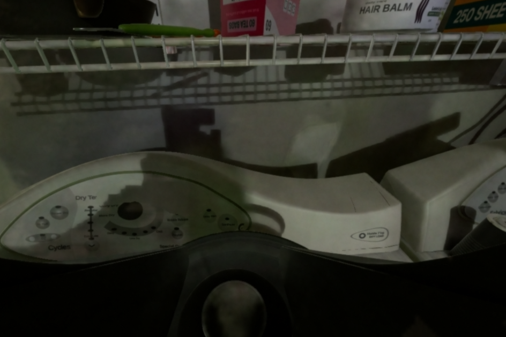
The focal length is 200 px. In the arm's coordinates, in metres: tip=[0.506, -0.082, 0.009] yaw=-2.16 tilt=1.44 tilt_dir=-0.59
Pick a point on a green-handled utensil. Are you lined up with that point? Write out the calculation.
Green-handled utensil: at (125, 28)
Going straight down, the gripper lands at: (233, 273)
Offset right in the image ≈ -0.095 m
Offset up in the image ≈ 0.149 m
Image right, in the arm's axes = (cos(yaw), sin(yaw)) = (cos(-2.16), sin(-2.16)) = (-0.556, -0.831)
Image up, in the arm's axes = (-sin(yaw), cos(yaw)) = (0.831, -0.556)
Move = offset right × image right + offset up × image up = -0.095 × (-0.556, -0.831) + 0.149 × (0.831, -0.556) = (0.177, -0.004) m
Target = tip + move = (0.506, -0.082) + (0.177, -0.004) = (0.683, -0.086) m
Distance to move = √(0.177² + (-0.004)²) = 0.177 m
Lined up (within 0.02 m)? 0.177 ≥ 0.02, so no
